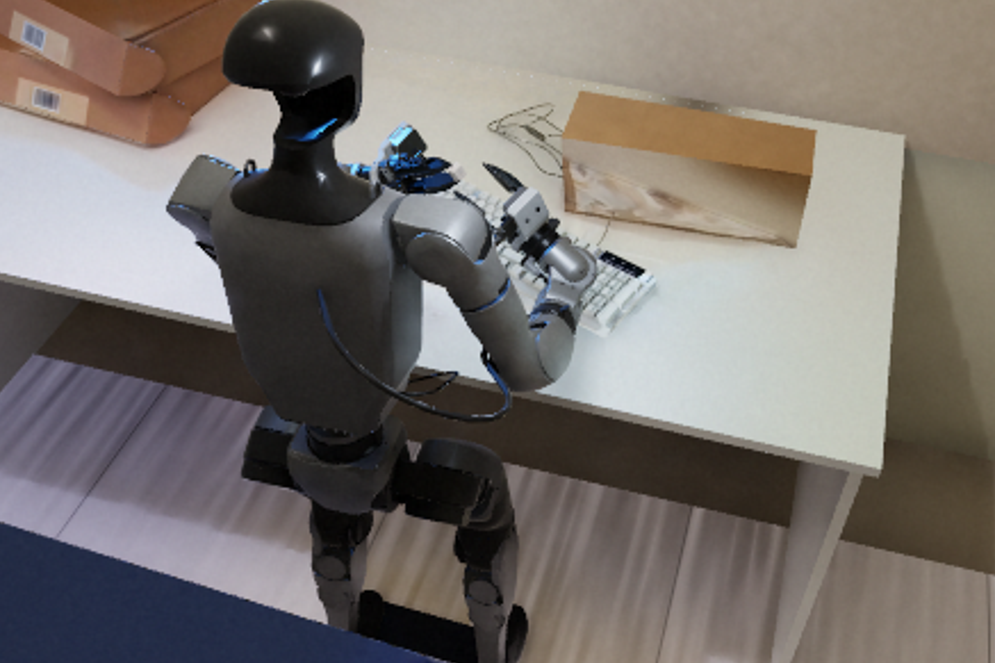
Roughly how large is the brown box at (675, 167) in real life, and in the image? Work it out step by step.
Actual size ≈ 35.2 cm
Edge pixels: (562, 149), (808, 190)
Size in pixels = √((808 - 562)² + (190 - 149)²) = 249 px
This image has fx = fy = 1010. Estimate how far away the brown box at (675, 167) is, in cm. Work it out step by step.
Depth = focal length × actual size / size in pixels = 1010 × 35.2 / 249 = 142.8 cm
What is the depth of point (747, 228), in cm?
149.9
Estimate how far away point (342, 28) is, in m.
0.973
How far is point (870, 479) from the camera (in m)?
2.193
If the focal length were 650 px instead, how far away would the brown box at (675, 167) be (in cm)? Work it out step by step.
Depth = focal length × actual size / size in pixels = 650 × 35.2 / 249 = 91.9 cm
